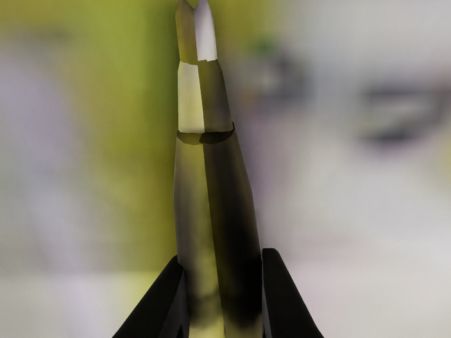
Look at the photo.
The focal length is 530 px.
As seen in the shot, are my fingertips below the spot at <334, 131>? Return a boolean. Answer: True
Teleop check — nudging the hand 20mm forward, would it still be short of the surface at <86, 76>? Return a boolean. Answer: False
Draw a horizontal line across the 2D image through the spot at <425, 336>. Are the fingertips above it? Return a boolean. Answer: True
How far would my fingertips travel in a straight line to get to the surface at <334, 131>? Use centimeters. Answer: 4.2cm
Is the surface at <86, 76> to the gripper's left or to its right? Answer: Left
